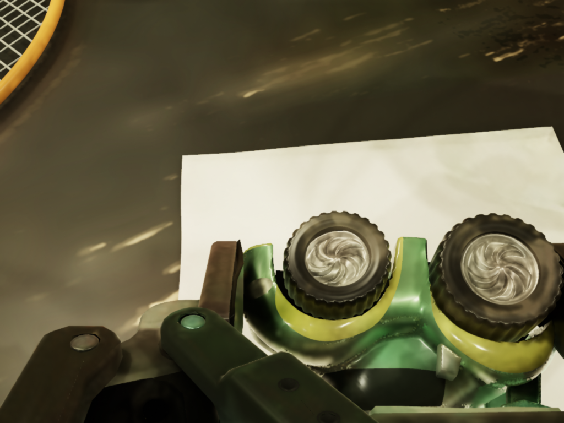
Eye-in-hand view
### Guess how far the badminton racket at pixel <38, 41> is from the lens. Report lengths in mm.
333mm

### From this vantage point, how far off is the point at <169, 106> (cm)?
31.7cm

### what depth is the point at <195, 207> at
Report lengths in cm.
27.8cm

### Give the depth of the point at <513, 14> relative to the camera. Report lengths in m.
0.340m

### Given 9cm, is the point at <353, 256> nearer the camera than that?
no

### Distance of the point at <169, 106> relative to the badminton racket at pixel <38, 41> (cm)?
8.0cm

